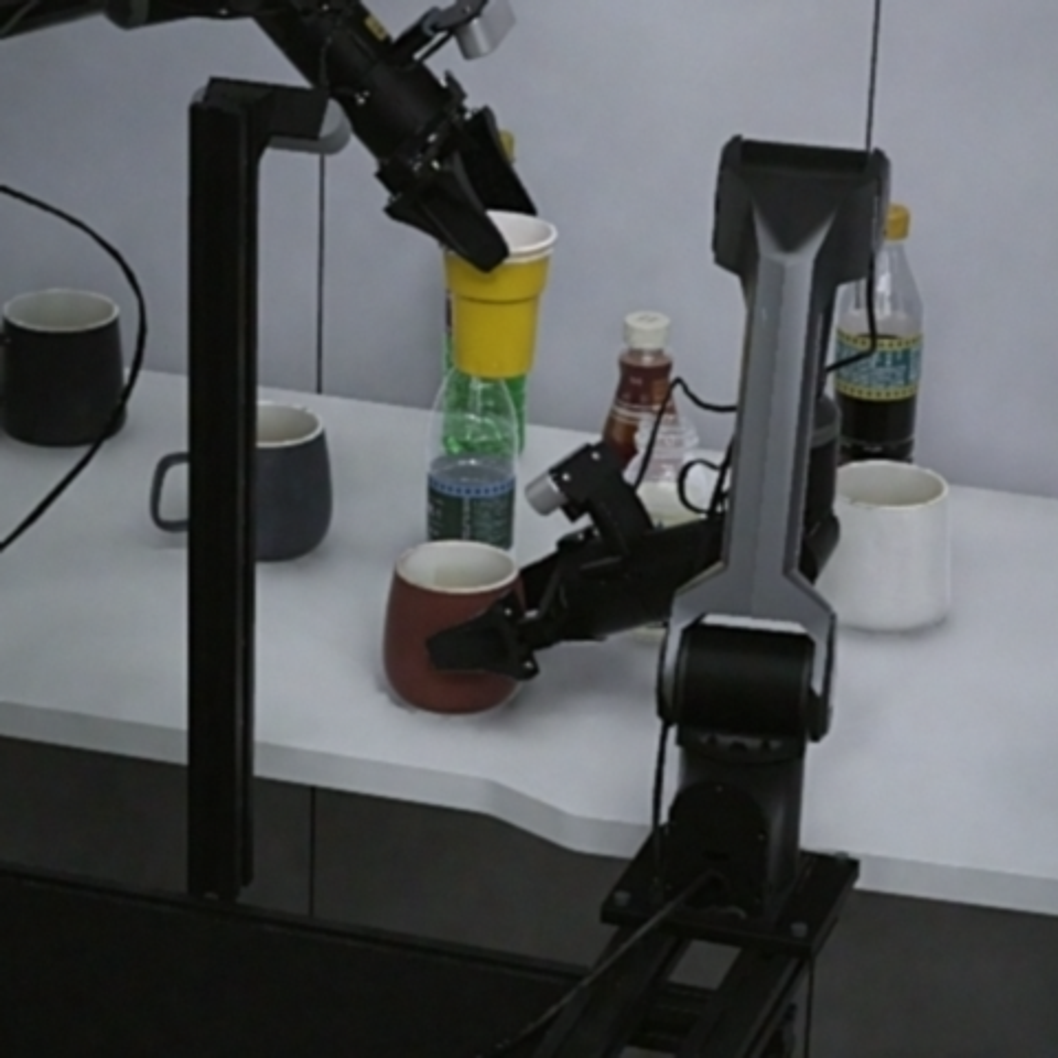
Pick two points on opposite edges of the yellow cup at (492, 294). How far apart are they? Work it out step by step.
Real size: about 5.9 cm
Edge pixels: (445, 285), (539, 303)
Size in the image = sqrt((539 - 445)^2 + (303 - 285)^2) = 96 px
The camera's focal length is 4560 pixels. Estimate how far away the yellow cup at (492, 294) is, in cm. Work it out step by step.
Depth = focal length * real size / size in the image = 4560 * 5.9 / 96 = 280.2 cm
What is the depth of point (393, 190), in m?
2.714
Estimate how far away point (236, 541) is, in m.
2.555
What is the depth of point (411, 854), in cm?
348.6
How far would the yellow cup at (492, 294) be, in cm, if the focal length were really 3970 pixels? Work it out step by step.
Depth = focal length * real size / size in the image = 3970 * 5.9 / 96 = 244.0 cm
